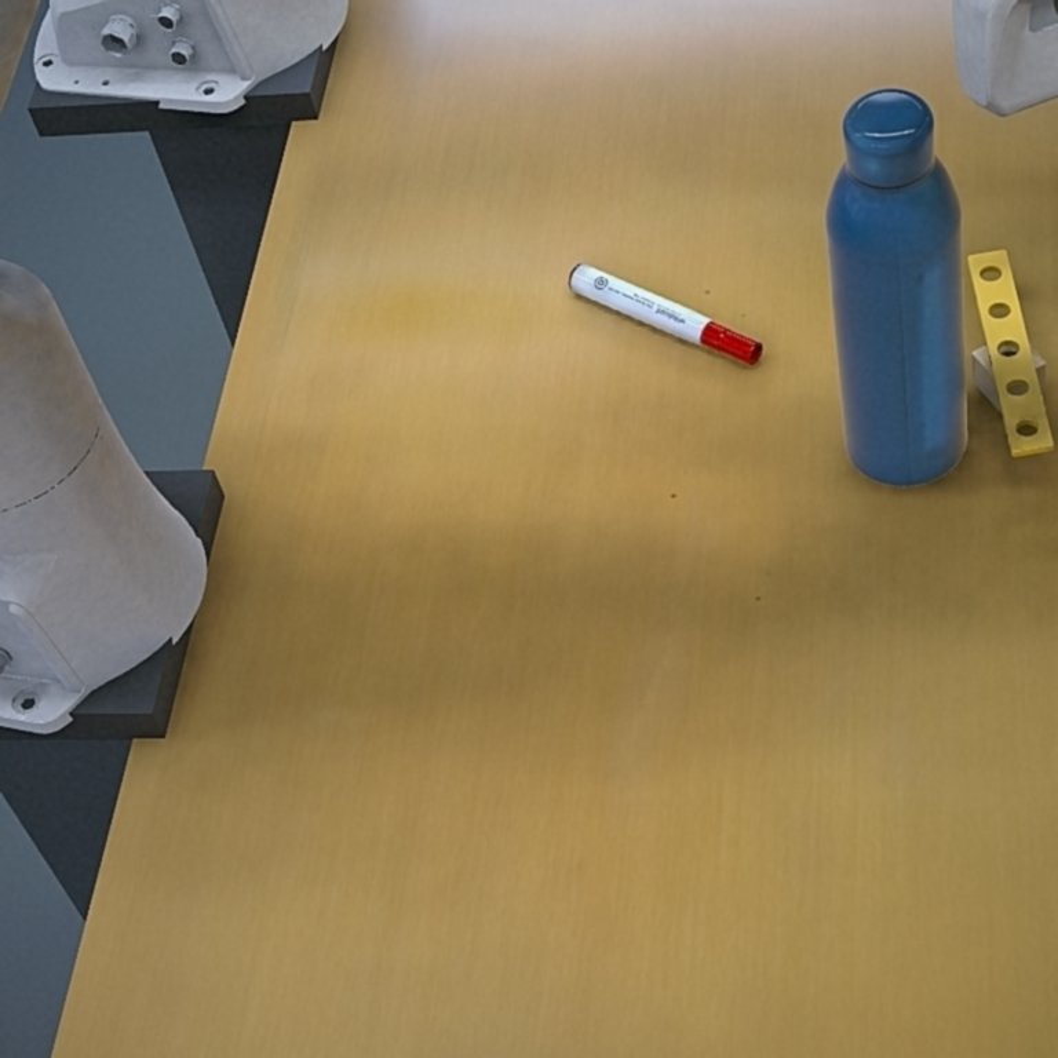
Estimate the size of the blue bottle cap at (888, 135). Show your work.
Physical size: about 4.9 cm
Endpoints: (888, 88), (888, 189)
Size in pixels = 189 - 88 = 101 px
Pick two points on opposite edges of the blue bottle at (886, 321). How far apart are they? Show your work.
Physical size: about 6.7 cm
Endpoints: (834, 326), (964, 316)
Size in pixels = sqrt((964 - 834)^2 + (326 - 316)^2) = 130 px
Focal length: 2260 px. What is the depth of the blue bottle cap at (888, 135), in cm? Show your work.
Depth = focal length * physical size / size in pixels = 2260 * 4.9 / 101 = 109.6 cm
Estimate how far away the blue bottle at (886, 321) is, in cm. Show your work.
Depth = focal length * physical size / size in pixels = 2260 * 6.7 / 130 = 116.5 cm
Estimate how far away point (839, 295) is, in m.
1.161
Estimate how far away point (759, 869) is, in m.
1.120
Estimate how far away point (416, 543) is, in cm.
128.8
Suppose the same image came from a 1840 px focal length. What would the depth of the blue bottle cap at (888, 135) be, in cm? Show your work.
Depth = focal length * physical size / size in pixels = 1840 * 4.9 / 101 = 89.3 cm
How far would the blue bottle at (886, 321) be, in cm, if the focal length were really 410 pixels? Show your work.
Depth = focal length * physical size / size in pixels = 410 * 6.7 / 130 = 21.1 cm
